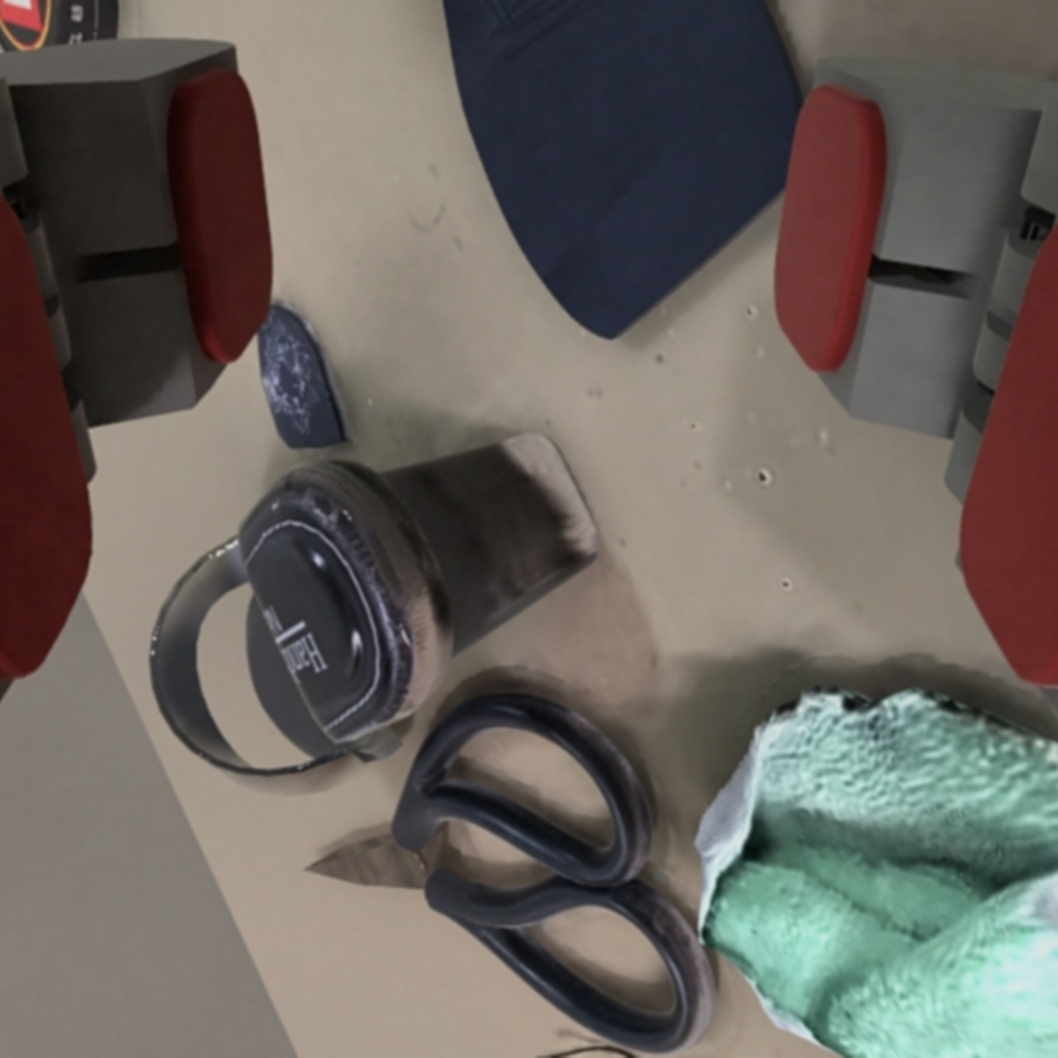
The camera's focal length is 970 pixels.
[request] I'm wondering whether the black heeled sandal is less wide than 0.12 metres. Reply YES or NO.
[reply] YES
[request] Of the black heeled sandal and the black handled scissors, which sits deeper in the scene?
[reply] The black handled scissors is deeper.
